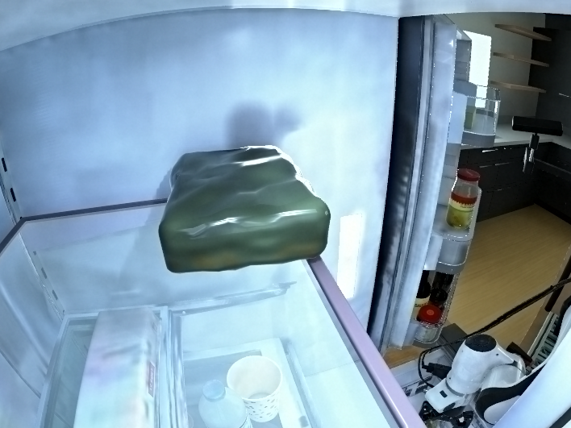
Q: Based on this photo, what's the distance between the pickle jar at pixel (462, 197) and the spot at (458, 317)?
A) 1.612m
B) 4.718m
C) 2.758m
D) 0.942m
A: A
Q: Looking at this photo, what's the depth of the pickle jar at pixel (462, 197)?
A) 0.368m
B) 0.736m
A: B
Q: For the spot at (474, 176) and the spot at (466, 292), which is farther from the camera?
A) the spot at (466, 292)
B) the spot at (474, 176)
A: A
Q: How far off is the spot at (123, 62) from the spot at (399, 356)?
A) 4.861m
B) 1.962m
C) 3.088m
A: B
Q: What's the depth of the spot at (222, 252) in this frame?
A) 0.273m
B) 0.506m
A: A
Q: Tell me the distance between the spot at (474, 176) and the spot at (231, 32).
A) 0.359m
B) 0.667m
A: B
Q: What's the camera's distance to the spot at (458, 317)?
A) 1.362m
B) 1.941m
A: B
